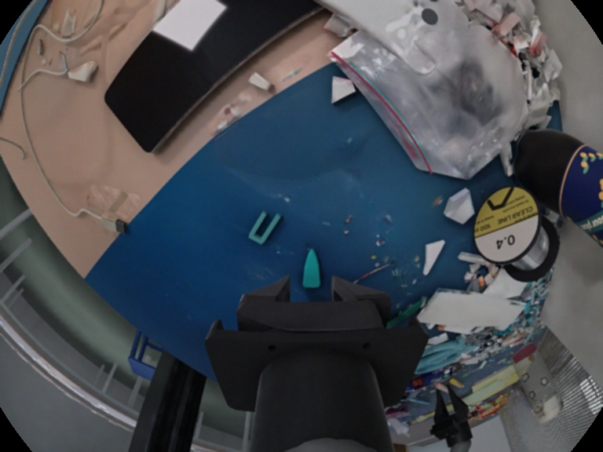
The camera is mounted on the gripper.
Please report the distance between the lens and the spool at (502, 242). Report lengths in millimeters. Spell it out.
One hundred forty-two millimetres.
What depth does the camera see the clear plastic bag at (455, 121) at (millimeters)? Spell it out.
One hundred twenty-five millimetres.
Could you estimate how far the white sheet at (451, 314) is from the camera (millimeters)? Spell it out.
Two hundred twenty-one millimetres.
